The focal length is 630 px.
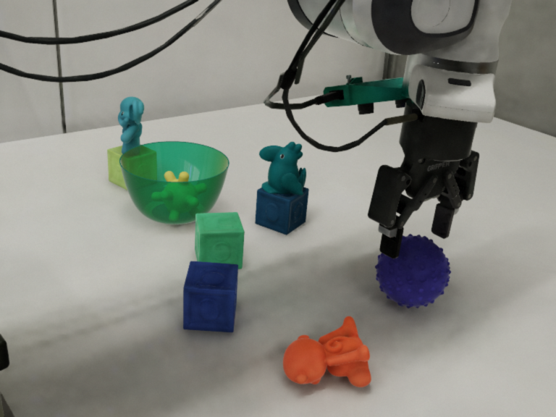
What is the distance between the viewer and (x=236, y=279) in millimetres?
672

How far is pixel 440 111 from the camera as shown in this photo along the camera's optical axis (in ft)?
1.847

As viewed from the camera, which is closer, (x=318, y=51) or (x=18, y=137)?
(x=18, y=137)

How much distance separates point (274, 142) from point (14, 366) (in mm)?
718

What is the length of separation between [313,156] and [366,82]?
0.511m

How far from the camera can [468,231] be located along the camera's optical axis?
93.8 centimetres

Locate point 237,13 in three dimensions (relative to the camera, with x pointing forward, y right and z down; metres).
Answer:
(1.318, -0.085, -0.407)

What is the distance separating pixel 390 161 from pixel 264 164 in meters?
0.241

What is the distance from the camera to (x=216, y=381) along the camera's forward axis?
1.985ft

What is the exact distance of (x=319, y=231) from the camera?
901mm

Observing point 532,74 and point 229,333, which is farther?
point 532,74

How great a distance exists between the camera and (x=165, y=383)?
598 millimetres

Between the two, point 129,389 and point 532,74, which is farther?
point 532,74

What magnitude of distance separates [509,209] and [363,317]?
1.396 feet

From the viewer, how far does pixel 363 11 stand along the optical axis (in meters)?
0.527

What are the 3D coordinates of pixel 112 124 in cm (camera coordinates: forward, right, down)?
(123.8, -32.4, -16.4)

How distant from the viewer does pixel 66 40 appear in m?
0.535
